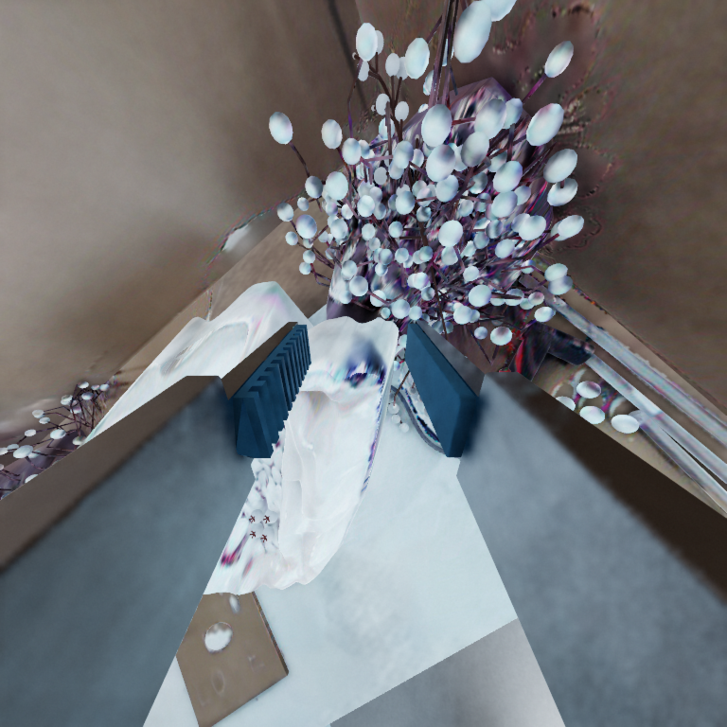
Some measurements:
**Question:** Looking at this photo, what's the depth of the translucent sticks near (657,417)?
A) 500 mm
B) 322 mm
C) 207 mm
**Answer:** C

**Question:** need distance the point at (482,135) to the point at (414,298)
A) 124 mm
B) 224 mm
**Answer:** A

**Question:** Which object lies further away from the lens, the point at (482,135) or the point at (664,499)?
A) the point at (664,499)
B) the point at (482,135)
**Answer:** B

**Question:** Depth of the point at (337,227) from the viewer?
A) 164 mm
B) 325 mm
C) 83 mm
D) 645 mm
**Answer:** A

**Question:** Tell me the depth offset from the point at (316,178) to the point at (614,356).
A) 23 mm
B) 75 mm
C) 42 mm
**Answer:** B

**Question:** Let me know whether the point at (414,298) is farther from the camera than 88 mm.
A) No
B) Yes
**Answer:** B

